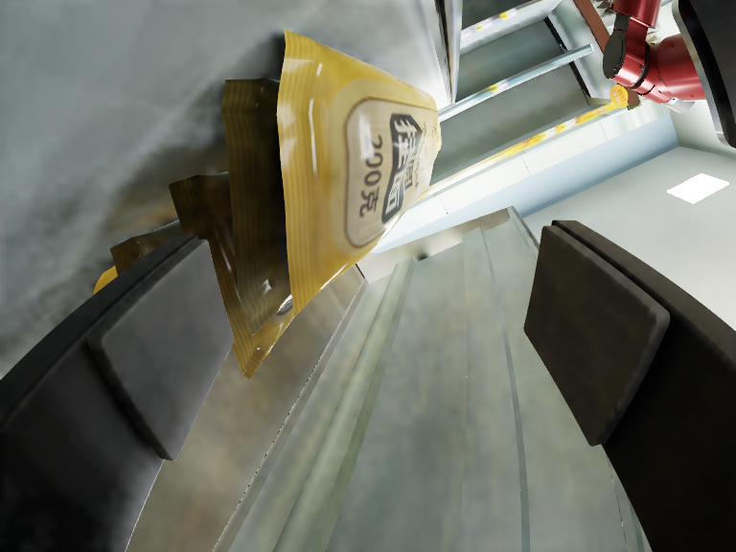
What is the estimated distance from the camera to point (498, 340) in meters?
0.357

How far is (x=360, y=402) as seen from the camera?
0.396m

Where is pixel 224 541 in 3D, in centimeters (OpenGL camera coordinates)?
(-16.4, -30.4, -26.9)

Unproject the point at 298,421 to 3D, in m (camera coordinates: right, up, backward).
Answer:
(-0.104, -0.218, -0.460)

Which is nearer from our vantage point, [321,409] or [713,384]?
[713,384]

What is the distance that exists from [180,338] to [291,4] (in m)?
0.078

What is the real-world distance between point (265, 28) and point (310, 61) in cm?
1.9

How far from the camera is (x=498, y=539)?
0.530ft

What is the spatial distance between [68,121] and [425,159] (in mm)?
185

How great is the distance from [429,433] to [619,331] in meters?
0.316

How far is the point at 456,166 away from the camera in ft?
6.104

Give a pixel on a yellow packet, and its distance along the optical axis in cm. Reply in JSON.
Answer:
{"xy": [353, 149], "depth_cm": 10.3}

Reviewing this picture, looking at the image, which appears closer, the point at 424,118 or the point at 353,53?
the point at 353,53

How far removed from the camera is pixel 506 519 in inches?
6.78

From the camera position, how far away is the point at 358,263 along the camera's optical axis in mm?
849

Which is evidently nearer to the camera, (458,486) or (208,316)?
(208,316)

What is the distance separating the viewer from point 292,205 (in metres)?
0.094

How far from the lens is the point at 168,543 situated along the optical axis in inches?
8.59
